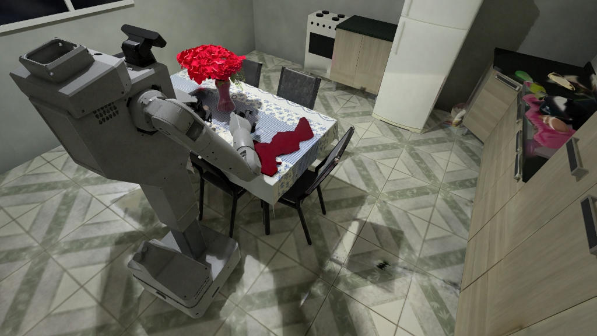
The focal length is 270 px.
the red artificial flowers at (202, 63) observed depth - 1.70m
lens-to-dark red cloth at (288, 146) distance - 1.75m
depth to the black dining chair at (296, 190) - 1.97m
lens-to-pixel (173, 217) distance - 1.40m
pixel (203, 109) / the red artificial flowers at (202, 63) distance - 0.29m
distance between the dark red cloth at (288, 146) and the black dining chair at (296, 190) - 0.38m
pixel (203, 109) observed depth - 1.72m
